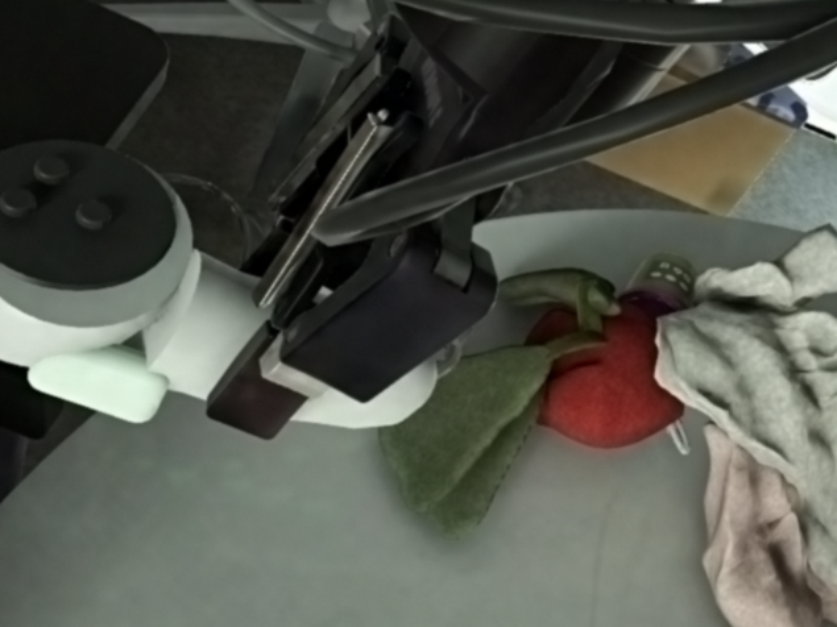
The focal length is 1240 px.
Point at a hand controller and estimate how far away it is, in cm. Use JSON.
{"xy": [48, 273], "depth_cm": 34.3}
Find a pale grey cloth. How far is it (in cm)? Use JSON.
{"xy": [829, 426], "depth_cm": 61.0}
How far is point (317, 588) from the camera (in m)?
0.526
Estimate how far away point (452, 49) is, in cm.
30.0
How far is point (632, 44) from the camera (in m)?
0.299
